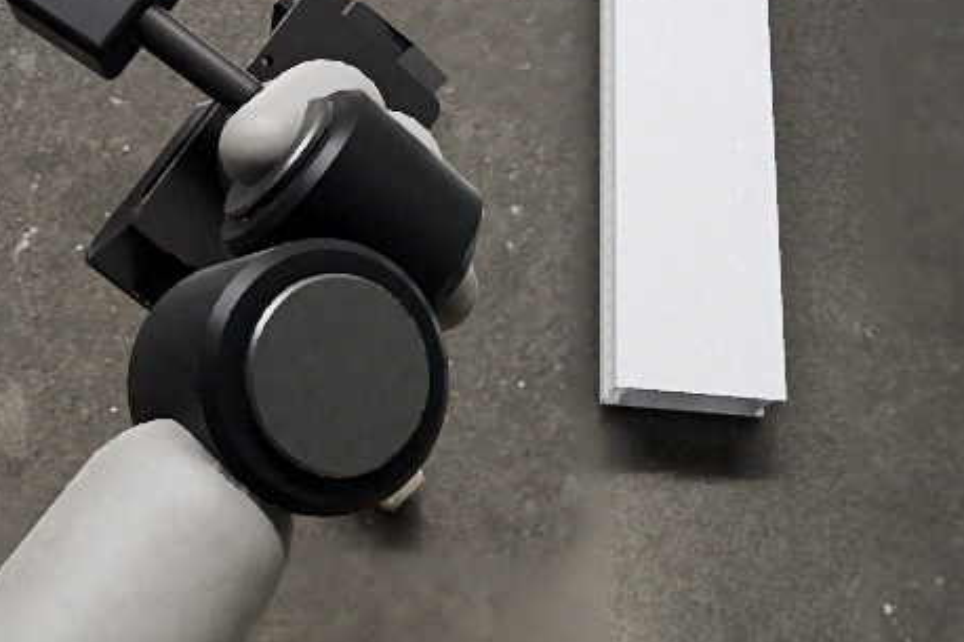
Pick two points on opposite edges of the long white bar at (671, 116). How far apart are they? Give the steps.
Actual size ≈ 9.1 cm
Edge pixels: (600, 116), (772, 116)
Size in the image = 772 − 600 = 172 px
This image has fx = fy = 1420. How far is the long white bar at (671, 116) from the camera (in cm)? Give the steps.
Depth = focal length × actual size / size in the image = 1420 × 9.1 / 172 = 75.1 cm
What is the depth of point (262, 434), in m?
0.31
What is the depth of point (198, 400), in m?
0.31
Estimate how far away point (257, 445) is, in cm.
31.2
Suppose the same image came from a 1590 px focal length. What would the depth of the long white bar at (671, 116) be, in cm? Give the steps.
Depth = focal length × actual size / size in the image = 1590 × 9.1 / 172 = 84.1 cm
